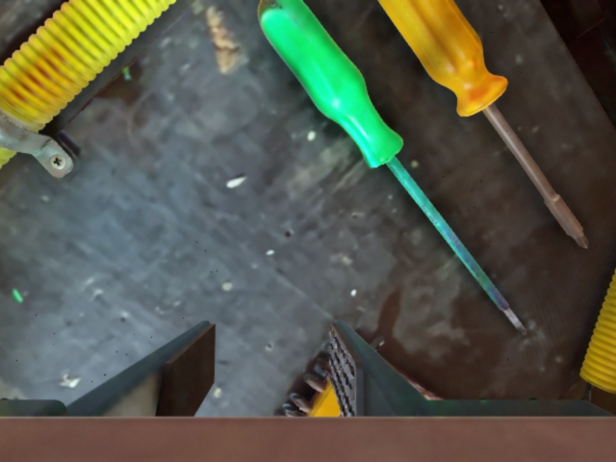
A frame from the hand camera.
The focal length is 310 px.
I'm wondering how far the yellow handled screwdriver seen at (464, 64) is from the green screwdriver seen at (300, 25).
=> 8.0 cm
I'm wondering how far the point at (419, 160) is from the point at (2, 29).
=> 21.4 cm
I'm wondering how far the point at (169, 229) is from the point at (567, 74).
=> 24.1 cm
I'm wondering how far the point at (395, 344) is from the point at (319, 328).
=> 5.0 cm
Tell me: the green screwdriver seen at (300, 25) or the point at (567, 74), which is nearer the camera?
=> the green screwdriver seen at (300, 25)
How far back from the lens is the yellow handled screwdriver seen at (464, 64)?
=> 15.0 cm
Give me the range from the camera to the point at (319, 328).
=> 18.4 cm
